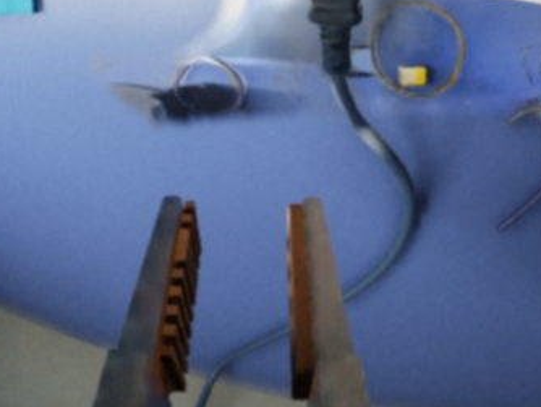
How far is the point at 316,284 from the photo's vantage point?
0.08 m

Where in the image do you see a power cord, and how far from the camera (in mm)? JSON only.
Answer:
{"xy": [345, 4], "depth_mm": 145}

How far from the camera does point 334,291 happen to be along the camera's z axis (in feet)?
0.27

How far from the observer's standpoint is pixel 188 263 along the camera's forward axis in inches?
3.50

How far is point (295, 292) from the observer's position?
0.266ft

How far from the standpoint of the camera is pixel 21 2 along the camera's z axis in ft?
0.75

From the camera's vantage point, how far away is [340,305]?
0.08m

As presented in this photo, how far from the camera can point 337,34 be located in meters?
0.15
